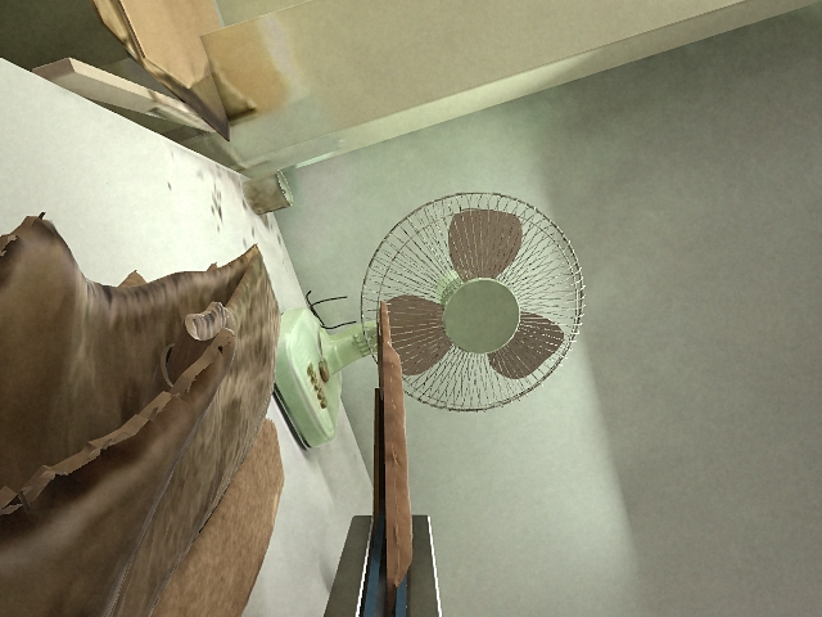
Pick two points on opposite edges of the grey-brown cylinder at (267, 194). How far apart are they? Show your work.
True size ≈ 7.7 cm
Edges: (261, 176), (273, 211)
Size in pixels = √((273 − 261)² + (211 − 176)²) = 37 px
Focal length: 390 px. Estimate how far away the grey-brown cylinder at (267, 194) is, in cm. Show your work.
Depth = focal length × true size / size in pixels = 390 × 7.7 / 37 = 81.2 cm
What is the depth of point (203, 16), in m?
0.867
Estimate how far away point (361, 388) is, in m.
1.118
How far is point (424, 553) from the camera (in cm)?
9.1
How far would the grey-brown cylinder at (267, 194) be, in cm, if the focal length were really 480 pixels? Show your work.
Depth = focal length × true size / size in pixels = 480 × 7.7 / 37 = 99.9 cm
